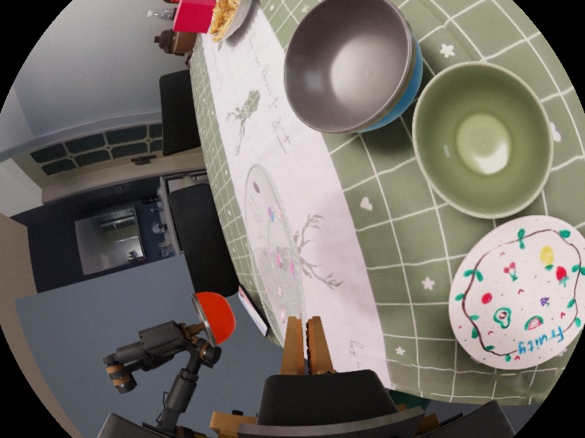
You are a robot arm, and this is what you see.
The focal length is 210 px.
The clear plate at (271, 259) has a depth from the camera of 7.3 inches.
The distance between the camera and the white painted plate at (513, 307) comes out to 3.8 inches.
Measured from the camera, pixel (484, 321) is 4.6 inches away.
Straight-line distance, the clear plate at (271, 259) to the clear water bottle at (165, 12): 36.9 inches.
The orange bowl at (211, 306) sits 14.4 inches from the camera.
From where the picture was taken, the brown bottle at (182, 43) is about 21.5 inches away.
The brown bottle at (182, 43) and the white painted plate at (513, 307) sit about 41.5 inches from each other.
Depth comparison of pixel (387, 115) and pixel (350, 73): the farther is pixel (350, 73).
